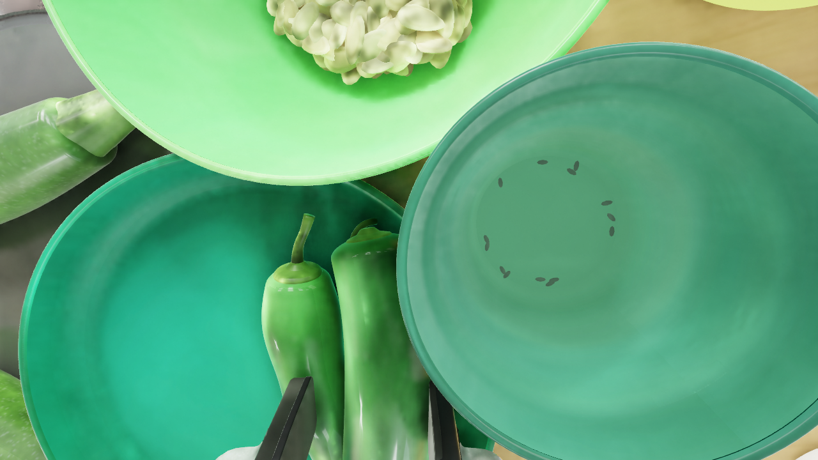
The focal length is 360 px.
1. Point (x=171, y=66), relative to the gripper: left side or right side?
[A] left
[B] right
[A] left
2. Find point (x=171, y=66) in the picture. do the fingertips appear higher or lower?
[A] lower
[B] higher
[A] lower
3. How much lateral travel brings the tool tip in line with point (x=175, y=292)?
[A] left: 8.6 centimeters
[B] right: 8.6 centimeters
[A] left: 8.6 centimeters
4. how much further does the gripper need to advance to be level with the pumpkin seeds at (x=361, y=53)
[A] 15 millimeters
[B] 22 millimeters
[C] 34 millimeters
[C] 34 millimeters
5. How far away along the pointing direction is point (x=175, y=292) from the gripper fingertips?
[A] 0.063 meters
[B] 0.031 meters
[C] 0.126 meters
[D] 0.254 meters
[B] 0.031 meters
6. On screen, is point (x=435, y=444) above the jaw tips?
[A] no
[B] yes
[A] no
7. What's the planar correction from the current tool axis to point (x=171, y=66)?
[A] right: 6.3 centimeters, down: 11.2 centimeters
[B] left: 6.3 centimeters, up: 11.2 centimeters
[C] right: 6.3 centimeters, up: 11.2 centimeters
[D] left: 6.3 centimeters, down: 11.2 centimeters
[B] left: 6.3 centimeters, up: 11.2 centimeters
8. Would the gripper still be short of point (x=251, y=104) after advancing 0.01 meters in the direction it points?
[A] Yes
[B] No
[A] Yes
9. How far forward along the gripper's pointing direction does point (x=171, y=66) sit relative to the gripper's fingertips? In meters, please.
0.016 meters
